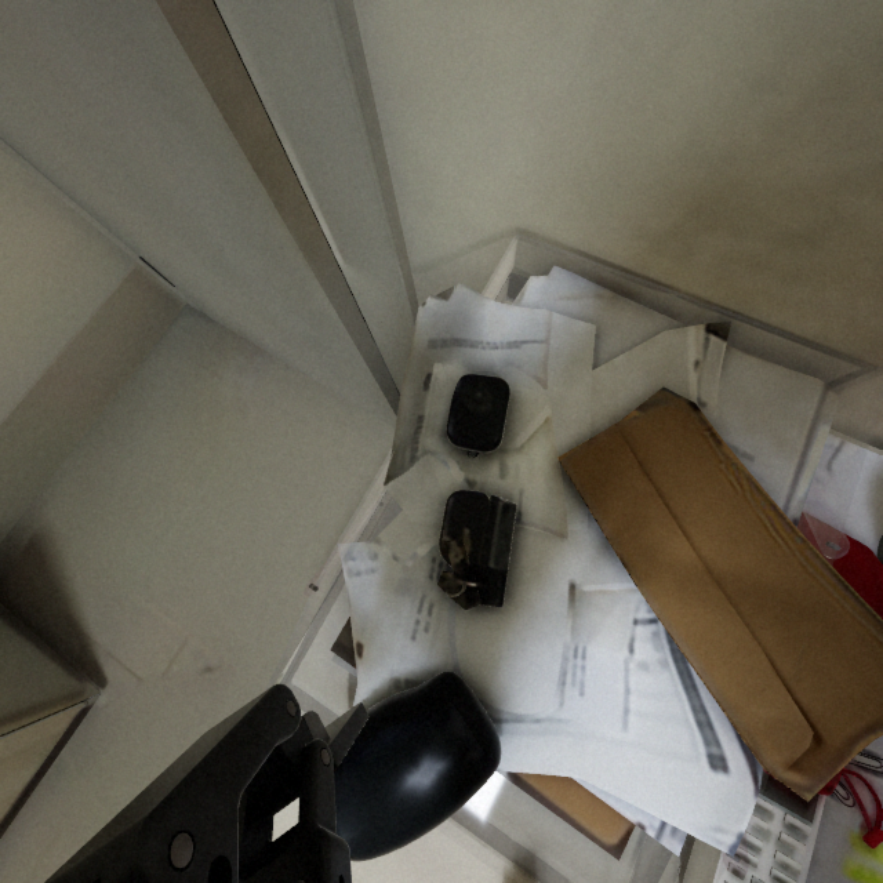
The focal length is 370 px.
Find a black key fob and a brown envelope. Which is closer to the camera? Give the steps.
Black key fob: pixel (484, 398), depth ≈ 25.5 cm
Brown envelope: pixel (745, 574), depth ≈ 21.1 cm
Compare the depths: 21.1 < 25.5
Answer: brown envelope
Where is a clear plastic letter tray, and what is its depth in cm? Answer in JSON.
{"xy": [840, 375], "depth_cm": 24.8}
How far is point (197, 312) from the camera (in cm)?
126.2
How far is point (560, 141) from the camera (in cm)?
21.1
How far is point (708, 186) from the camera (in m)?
0.194
